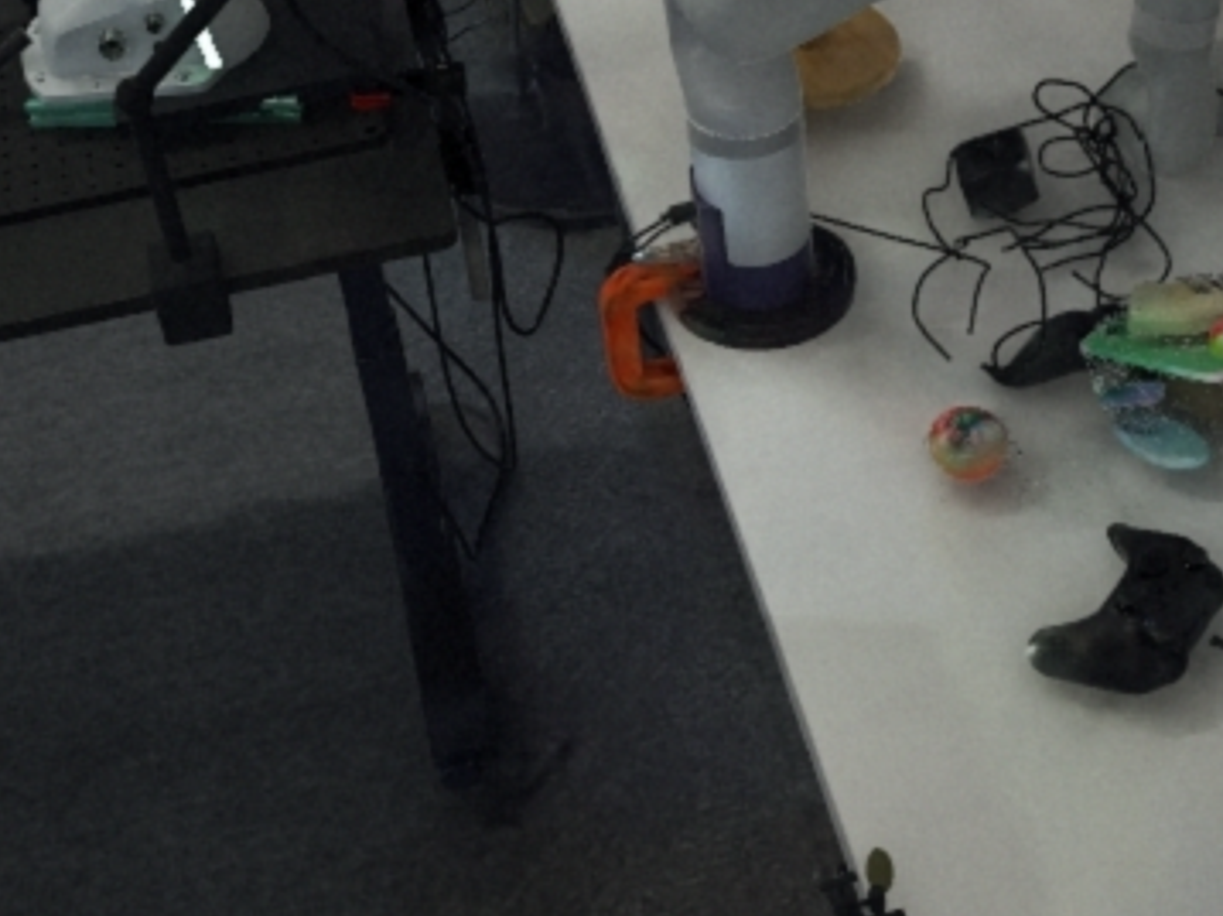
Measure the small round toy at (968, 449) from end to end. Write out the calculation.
Actual size ≈ 5.8 cm
Opposite edges: (968, 406), (968, 481)
Size in pixels = 481 − 406 = 75 px
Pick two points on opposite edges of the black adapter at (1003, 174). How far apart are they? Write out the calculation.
Actual size ≈ 6.4 cm
Opposite edges: (960, 187), (1034, 165)
Size in pixels = √((1034 − 960)² + (187 − 165)²) = 77 px
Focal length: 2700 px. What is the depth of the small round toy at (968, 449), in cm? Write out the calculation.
Depth = focal length × actual size ÷ size in pixels = 2700 × 5.8 ÷ 75 = 208.8 cm
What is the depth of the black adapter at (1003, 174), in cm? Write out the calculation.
Depth = focal length × actual size ÷ size in pixels = 2700 × 6.4 ÷ 77 = 224.4 cm
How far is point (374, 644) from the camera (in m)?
3.028
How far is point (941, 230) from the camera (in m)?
2.298
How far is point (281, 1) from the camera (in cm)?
252.3
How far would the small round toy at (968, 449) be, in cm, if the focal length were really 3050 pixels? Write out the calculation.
Depth = focal length × actual size ÷ size in pixels = 3050 × 5.8 ÷ 75 = 235.9 cm
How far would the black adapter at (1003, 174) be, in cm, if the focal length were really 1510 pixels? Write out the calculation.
Depth = focal length × actual size ÷ size in pixels = 1510 × 6.4 ÷ 77 = 125.5 cm
